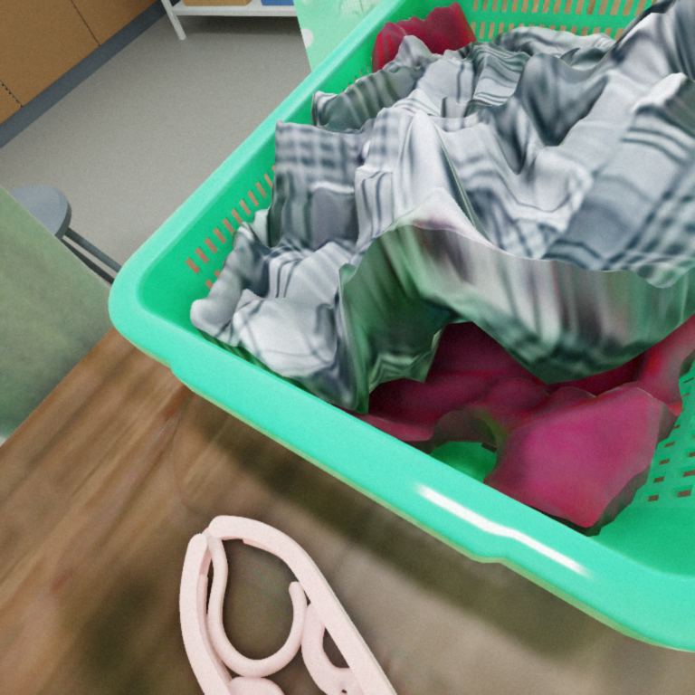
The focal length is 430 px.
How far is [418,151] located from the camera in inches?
4.98

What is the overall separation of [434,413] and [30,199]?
3.961 feet

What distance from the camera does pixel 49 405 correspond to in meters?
0.319

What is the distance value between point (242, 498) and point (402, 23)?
327mm

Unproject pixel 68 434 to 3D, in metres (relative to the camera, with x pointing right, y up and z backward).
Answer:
(-0.197, -0.062, -0.301)

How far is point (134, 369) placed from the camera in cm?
31.9

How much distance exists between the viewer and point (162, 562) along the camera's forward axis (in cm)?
24.3

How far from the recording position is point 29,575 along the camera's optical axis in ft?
0.835

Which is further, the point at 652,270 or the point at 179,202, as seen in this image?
the point at 179,202

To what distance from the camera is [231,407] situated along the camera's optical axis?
158 mm

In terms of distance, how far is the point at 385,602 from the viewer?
0.210 metres

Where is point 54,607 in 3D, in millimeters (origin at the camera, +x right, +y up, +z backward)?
(-166, -148, -242)

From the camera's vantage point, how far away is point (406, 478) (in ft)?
0.427

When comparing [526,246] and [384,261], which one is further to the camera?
[526,246]

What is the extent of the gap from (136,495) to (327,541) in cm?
12.7

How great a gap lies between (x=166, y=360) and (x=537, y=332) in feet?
0.461

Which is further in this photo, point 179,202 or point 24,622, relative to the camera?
point 179,202
